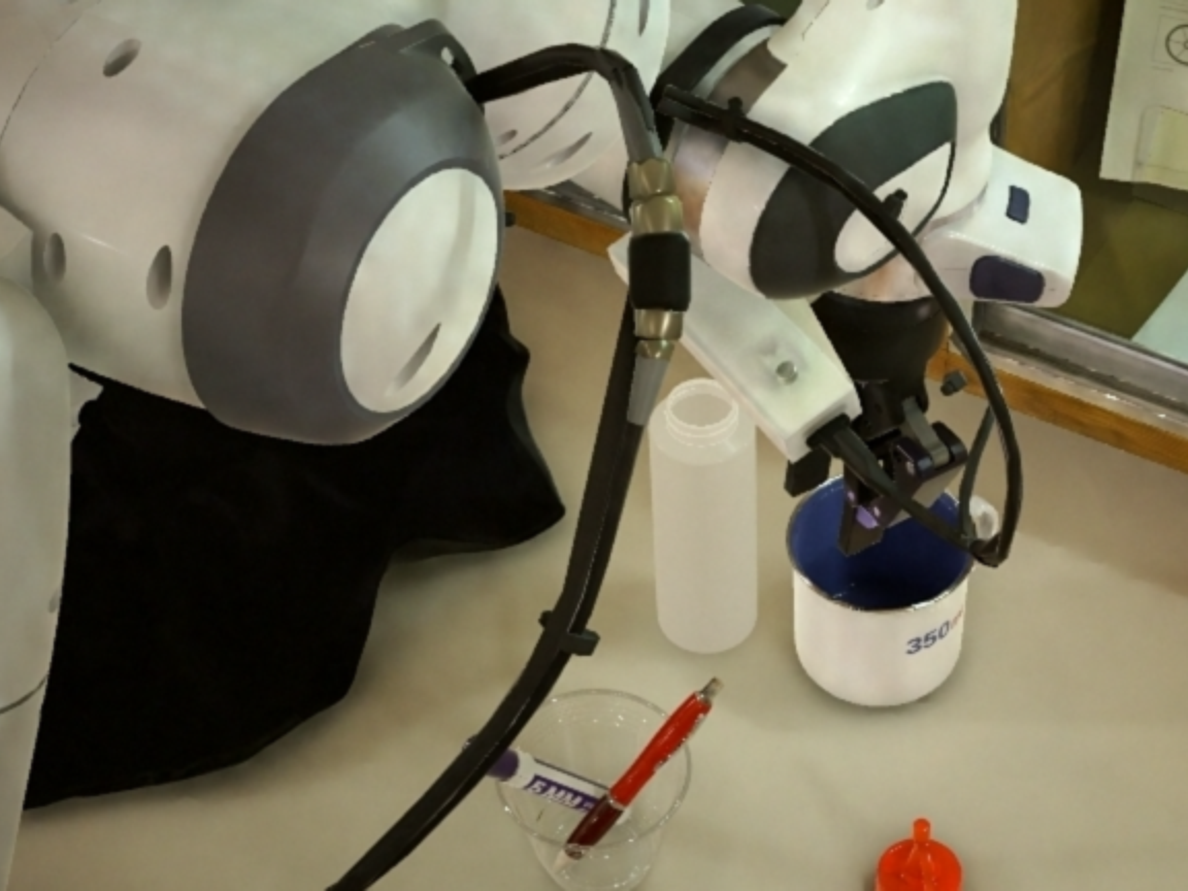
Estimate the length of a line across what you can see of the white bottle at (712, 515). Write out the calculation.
True span ≈ 5.2 cm
Edges: (654, 518), (756, 513)
Apparent span = √((756 − 654)² + (518 − 513)²) = 102 px
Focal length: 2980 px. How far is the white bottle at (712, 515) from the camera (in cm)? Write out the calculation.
Depth = focal length × true span ÷ apparent span = 2980 × 5.2 ÷ 102 = 151.9 cm
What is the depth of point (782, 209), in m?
1.114
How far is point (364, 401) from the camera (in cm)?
77.0
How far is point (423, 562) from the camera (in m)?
1.615
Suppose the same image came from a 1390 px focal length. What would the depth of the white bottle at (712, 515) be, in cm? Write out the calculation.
Depth = focal length × true span ÷ apparent span = 1390 × 5.2 ÷ 102 = 70.9 cm
